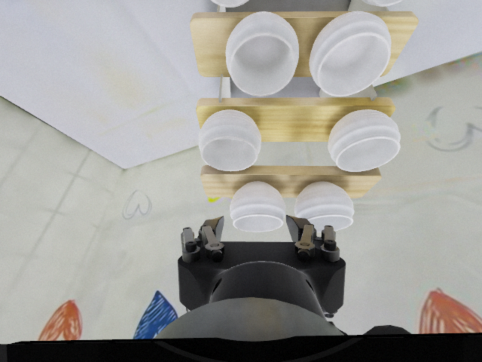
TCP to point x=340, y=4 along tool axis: 58mm
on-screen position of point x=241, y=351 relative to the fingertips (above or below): below
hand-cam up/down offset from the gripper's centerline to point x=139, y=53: up 207mm
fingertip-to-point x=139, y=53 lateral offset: left 160mm
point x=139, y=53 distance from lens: 310mm
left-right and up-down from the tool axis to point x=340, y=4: right 101mm, up 243mm
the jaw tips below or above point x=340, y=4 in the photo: below
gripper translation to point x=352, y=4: right 112mm, up 238mm, forward 51mm
